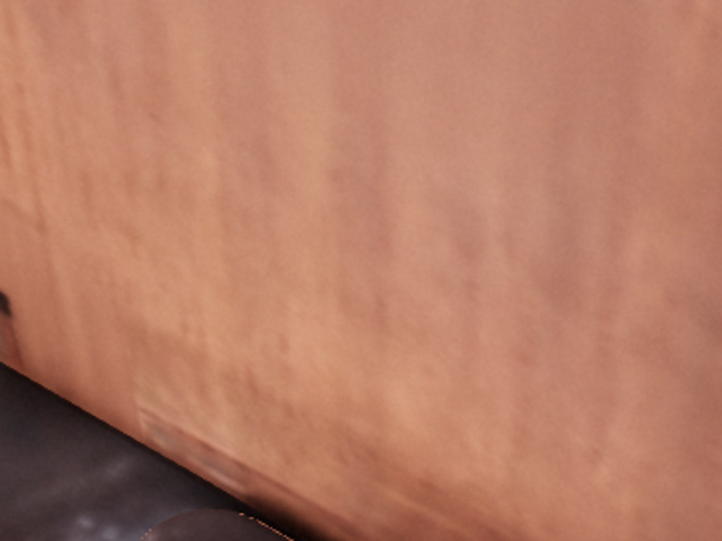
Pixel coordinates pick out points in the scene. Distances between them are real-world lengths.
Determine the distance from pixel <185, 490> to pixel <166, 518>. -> About 4 millimetres, straight-line.
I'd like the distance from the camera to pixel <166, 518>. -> That's 212 millimetres.
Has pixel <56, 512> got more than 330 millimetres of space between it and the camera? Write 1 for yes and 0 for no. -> 0
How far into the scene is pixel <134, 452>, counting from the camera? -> The depth is 217 millimetres.
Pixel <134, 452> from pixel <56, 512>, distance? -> About 11 millimetres apart.
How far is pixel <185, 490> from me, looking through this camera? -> 214 millimetres or so.
